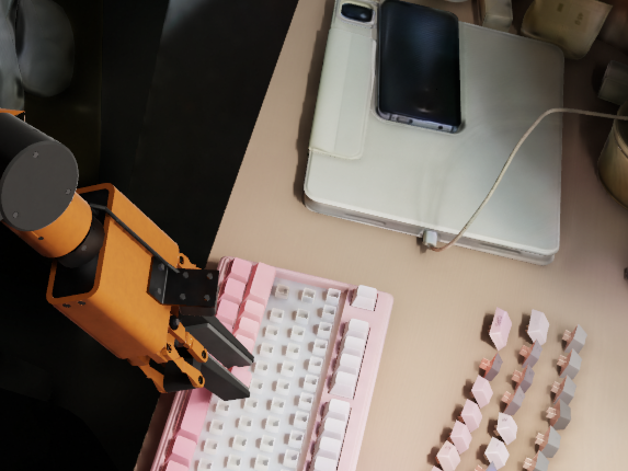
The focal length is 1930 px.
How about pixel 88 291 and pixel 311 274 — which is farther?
pixel 311 274

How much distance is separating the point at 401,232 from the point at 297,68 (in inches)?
8.26

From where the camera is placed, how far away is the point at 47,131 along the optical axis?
235.4cm

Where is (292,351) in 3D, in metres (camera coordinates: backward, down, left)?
(-1.453, 0.087, 0.017)

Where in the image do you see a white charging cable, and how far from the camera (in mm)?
[429, 237], 1588 mm

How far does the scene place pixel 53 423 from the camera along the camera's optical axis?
177.9 cm

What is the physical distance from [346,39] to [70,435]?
0.442m

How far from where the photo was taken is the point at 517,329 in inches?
61.03

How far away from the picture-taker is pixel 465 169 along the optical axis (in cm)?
165.0

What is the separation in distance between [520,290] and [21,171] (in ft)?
2.073

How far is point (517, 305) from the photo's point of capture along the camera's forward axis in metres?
1.570

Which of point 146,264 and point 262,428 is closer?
point 146,264

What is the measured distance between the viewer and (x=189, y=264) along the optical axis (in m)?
1.308

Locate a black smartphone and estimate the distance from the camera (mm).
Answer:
(420, 65), 1720 mm

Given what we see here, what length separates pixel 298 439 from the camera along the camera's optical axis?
1389 mm

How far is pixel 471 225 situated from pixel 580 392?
177 mm

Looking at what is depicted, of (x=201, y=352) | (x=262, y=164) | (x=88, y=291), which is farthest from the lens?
(x=262, y=164)

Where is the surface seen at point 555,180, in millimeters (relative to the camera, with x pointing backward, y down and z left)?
(-1666, -48, -209)

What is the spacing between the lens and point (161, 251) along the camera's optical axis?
1.268 meters

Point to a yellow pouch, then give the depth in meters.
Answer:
(577, 13), 1.783 meters
